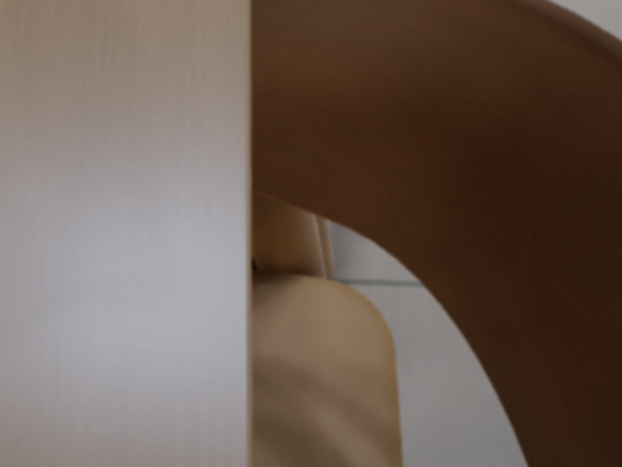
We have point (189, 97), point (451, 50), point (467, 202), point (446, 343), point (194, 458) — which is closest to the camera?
point (194, 458)

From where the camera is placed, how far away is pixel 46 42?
29.3cm

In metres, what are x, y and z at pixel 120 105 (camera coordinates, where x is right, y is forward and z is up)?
(-0.051, 0.290, 0.034)

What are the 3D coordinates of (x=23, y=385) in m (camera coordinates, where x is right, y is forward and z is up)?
(-0.067, 0.256, -0.035)

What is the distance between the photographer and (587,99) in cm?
36.5

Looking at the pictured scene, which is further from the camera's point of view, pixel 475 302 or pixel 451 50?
pixel 475 302

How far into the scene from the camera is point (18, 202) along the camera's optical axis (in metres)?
0.274

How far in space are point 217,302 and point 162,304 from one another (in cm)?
1.4

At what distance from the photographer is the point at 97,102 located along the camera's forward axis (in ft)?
0.947

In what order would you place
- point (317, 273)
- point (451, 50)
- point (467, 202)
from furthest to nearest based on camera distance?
point (317, 273), point (467, 202), point (451, 50)

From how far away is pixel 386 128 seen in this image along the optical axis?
423 mm

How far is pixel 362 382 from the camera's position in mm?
591

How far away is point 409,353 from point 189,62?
0.815 m

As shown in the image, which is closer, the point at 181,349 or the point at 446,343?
the point at 181,349

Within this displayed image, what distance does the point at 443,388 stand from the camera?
3.538 ft

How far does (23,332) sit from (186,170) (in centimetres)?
5.9

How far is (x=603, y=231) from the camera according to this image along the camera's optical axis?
385 mm

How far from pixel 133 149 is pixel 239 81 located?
3.6 cm

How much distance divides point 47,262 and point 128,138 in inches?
1.58

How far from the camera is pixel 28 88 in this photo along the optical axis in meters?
0.287

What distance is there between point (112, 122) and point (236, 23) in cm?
4.7

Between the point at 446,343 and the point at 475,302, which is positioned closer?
the point at 475,302

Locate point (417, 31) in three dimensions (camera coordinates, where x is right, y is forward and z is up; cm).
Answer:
(3.7, 38.3, 7.1)
